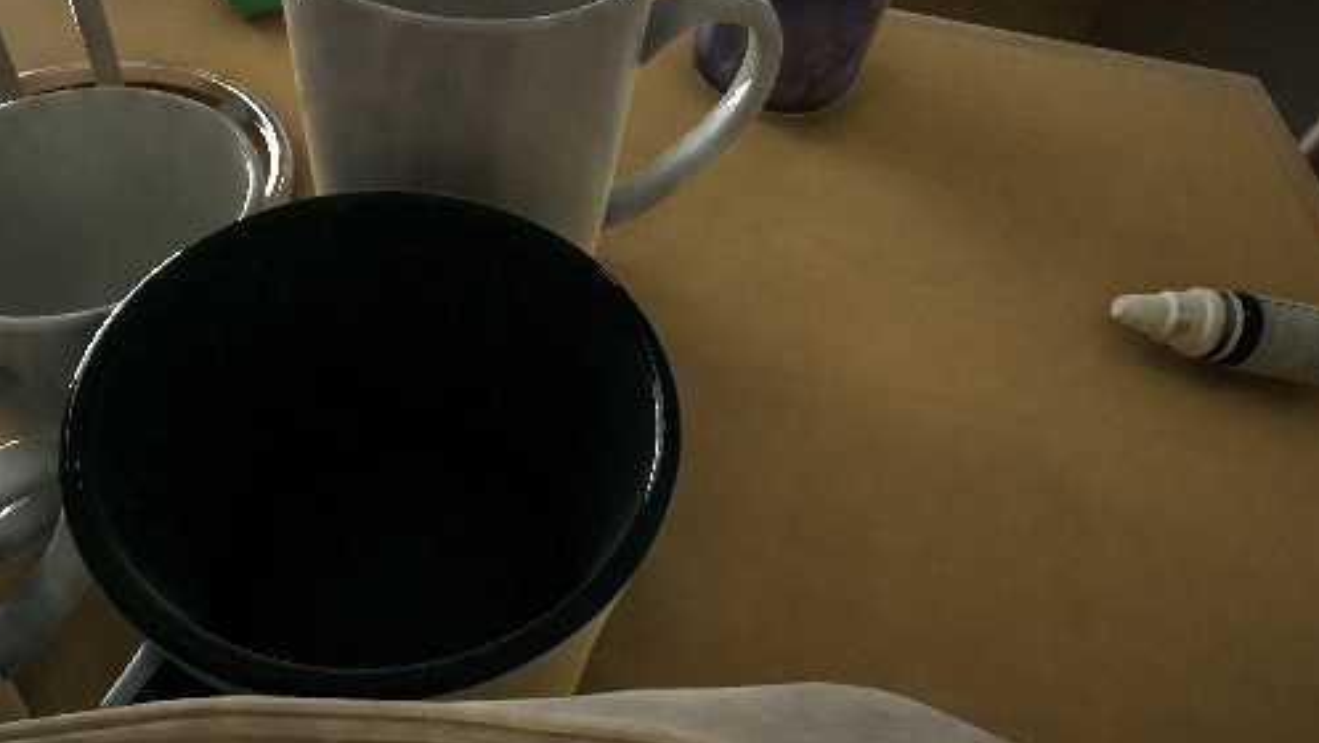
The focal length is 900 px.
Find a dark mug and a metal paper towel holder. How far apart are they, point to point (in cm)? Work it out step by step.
Dark mug: at (471, 423), depth ≈ 23.4 cm
Metal paper towel holder: at (88, 9), depth ≈ 26.8 cm
Difference across the image ≈ 16.7 cm
Depth difference = 26.8 - 23.4 = 3.4 cm
Straight-line distance = √(difference across the image² + depth difference²) = √(16.7² + 3.4²) = 17.0 cm
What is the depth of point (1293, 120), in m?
1.163
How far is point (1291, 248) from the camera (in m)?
0.350
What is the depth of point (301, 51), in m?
0.205
